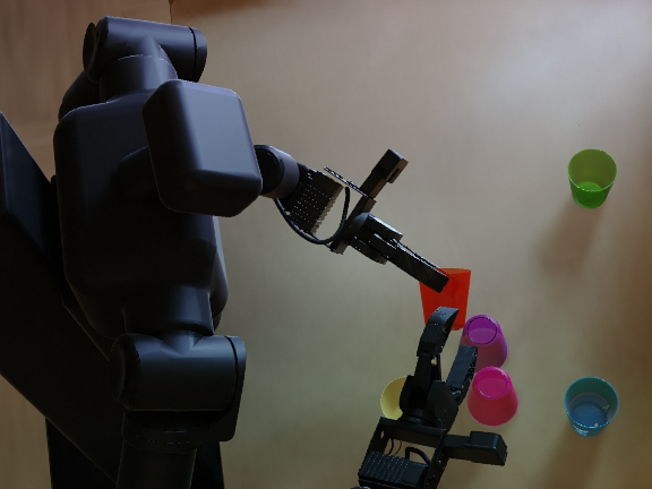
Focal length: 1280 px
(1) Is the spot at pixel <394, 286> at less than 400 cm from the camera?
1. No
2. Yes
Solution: 2
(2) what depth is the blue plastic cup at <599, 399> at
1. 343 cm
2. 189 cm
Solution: 2
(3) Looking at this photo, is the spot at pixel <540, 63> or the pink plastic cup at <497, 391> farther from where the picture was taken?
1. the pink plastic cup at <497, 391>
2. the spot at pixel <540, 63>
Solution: 2
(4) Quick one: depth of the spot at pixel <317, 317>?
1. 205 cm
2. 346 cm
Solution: 1
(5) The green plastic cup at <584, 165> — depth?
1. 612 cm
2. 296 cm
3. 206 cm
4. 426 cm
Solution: 3
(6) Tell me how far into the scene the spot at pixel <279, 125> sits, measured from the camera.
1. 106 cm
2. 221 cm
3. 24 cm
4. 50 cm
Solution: 2
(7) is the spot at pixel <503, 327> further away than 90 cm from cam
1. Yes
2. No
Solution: 1
